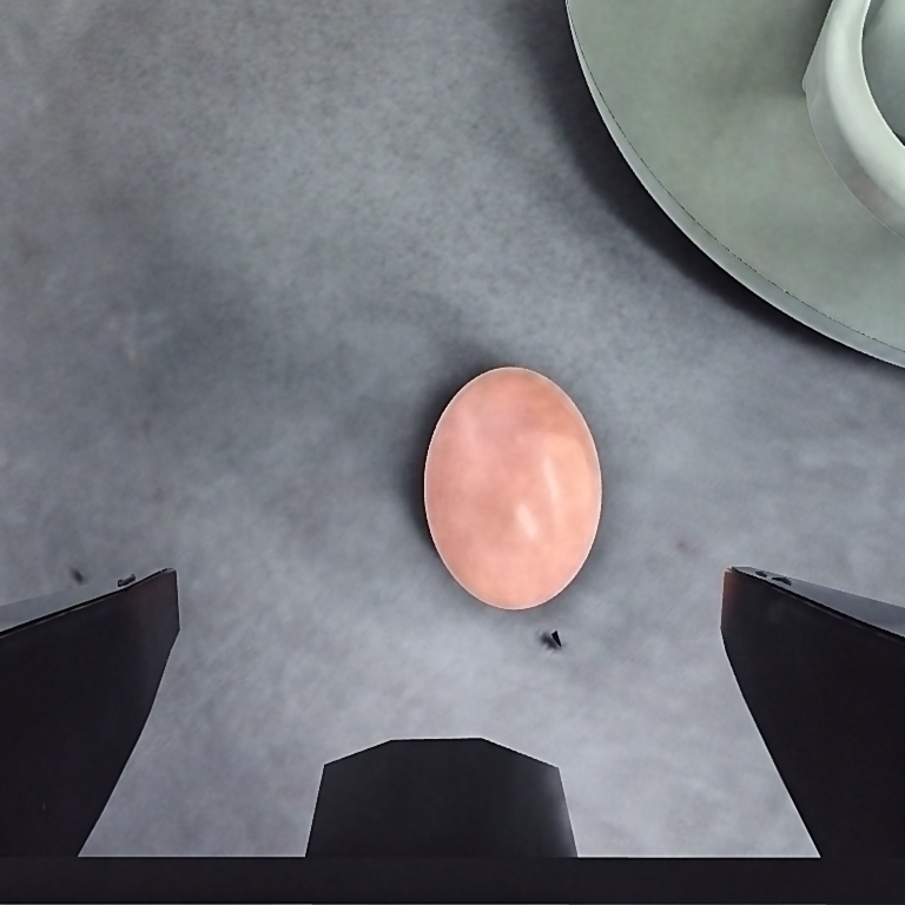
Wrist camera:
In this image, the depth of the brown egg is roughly 21 cm.
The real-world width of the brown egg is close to 4 cm.
